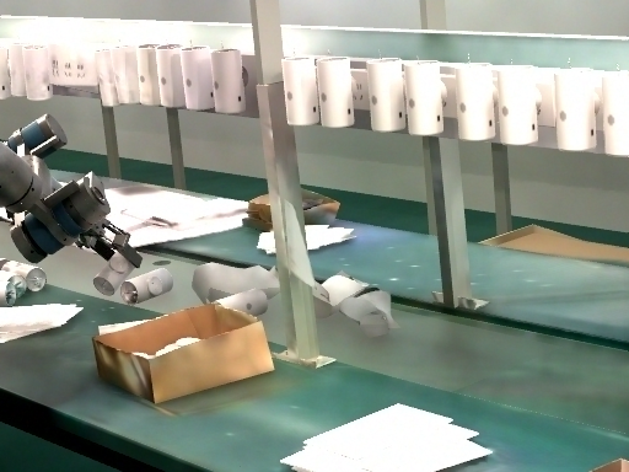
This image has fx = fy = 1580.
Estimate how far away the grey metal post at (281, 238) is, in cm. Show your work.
Physical size ≈ 39.3 cm
Edge pixels: (258, 105), (304, 364)
Size in pixels = √((304 − 258)² + (364 − 105)²) = 263 px
Distance from the camera = focal length × physical size ÷ size in pixels = 1580 × 39.3 ÷ 263 = 236.1 cm
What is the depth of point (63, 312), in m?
2.686
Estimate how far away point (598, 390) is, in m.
2.165
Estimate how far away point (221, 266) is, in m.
2.712
